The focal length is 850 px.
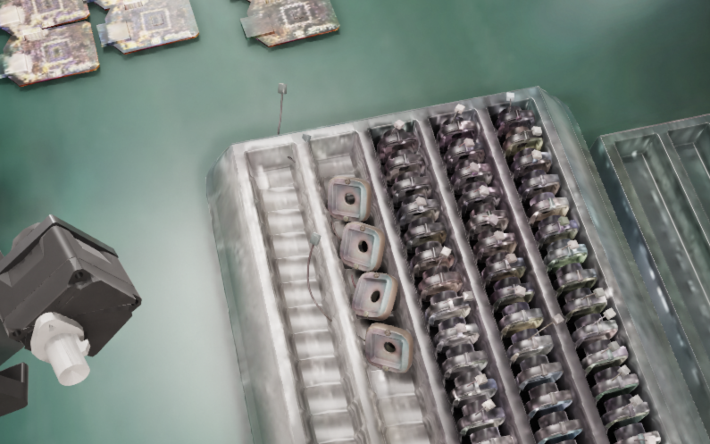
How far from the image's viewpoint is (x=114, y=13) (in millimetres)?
567

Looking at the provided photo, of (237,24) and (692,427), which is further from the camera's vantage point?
(237,24)

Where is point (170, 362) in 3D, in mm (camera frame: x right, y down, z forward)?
(-100, 76, 467)

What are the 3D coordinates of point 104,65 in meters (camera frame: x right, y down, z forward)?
(-0.160, -0.100, 0.555)

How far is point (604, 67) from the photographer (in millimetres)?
562

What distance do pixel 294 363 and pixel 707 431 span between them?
220 mm

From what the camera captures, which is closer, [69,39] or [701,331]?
[701,331]

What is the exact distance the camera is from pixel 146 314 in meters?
0.479

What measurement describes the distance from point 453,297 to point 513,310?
0.104 feet

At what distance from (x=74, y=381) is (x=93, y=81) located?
0.373 metres

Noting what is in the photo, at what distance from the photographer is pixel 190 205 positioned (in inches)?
20.09

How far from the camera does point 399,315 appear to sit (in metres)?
0.447

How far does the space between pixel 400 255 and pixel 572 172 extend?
11.0 centimetres

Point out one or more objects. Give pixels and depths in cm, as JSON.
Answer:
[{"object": "circuit board", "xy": [293, 20], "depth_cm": 56.8}]

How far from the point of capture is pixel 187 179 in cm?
51.8

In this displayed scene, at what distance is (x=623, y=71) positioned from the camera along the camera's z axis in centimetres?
56.1

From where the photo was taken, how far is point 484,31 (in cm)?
57.3

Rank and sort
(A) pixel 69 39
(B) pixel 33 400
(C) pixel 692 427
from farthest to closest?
(A) pixel 69 39 → (B) pixel 33 400 → (C) pixel 692 427
